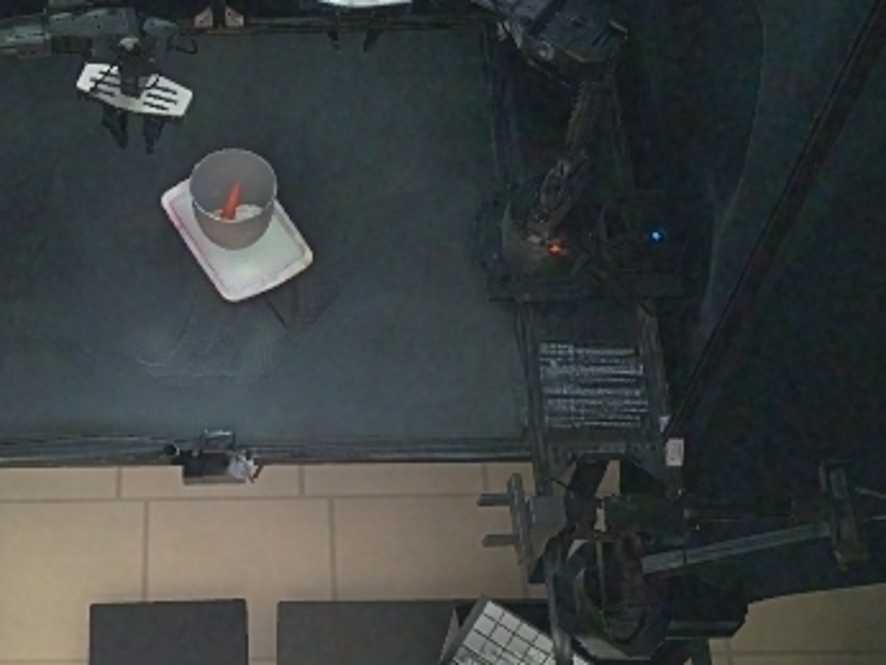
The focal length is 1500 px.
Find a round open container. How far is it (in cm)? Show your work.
Position in the image: (234, 170)
Edges: (233, 148), (233, 250)
Size in pixels = 250 − 148 = 102 px
Real size ≈ 14.6 cm
Distance from the camera = focal length × real size / size in pixels = 1500 × 14.6 / 102 = 214.7 cm
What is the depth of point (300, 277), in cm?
216.8
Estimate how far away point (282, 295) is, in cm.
215.4
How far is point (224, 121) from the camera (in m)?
2.31
